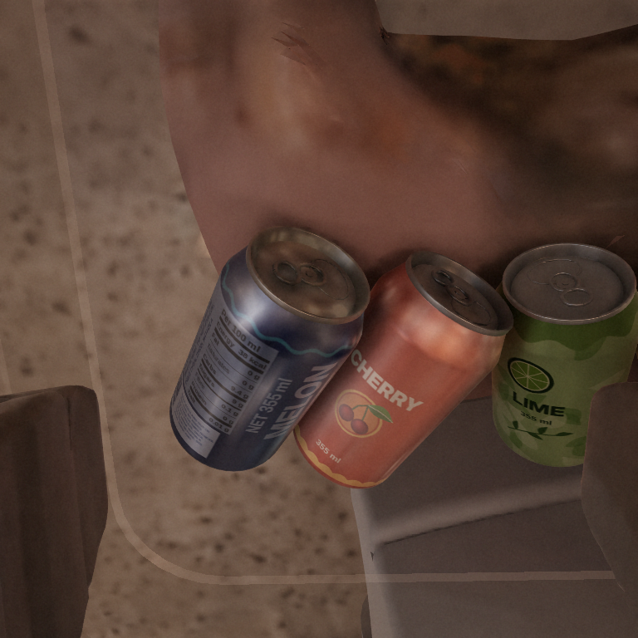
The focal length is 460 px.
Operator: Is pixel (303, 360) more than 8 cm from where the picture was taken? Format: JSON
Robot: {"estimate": true}
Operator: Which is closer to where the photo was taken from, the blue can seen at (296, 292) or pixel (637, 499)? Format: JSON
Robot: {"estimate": "pixel (637, 499)"}
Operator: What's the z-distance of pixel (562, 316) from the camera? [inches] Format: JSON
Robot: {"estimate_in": 8.0}
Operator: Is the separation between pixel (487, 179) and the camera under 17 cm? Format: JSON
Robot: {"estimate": false}
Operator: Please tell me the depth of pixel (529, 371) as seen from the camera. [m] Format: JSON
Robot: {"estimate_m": 0.220}
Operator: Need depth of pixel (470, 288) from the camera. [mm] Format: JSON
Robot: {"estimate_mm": 221}
